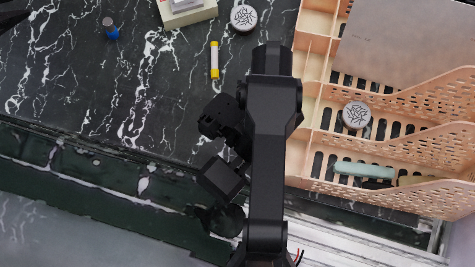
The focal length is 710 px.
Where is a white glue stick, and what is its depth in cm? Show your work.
Location: (215, 59)
Opposite edges: (214, 40), (215, 79)
Size in the image = √((215 − 214)² + (79 − 40)²) = 39 px
True size ≈ 7.1 cm
Distance from the camera = focal length × true size ÷ size in the image = 710 × 7.1 ÷ 39 = 129.3 cm
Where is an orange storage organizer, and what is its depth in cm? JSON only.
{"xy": [316, 56], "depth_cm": 126.8}
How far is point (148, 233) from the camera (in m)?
1.198
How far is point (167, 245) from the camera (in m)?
1.195
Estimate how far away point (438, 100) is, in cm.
112.3
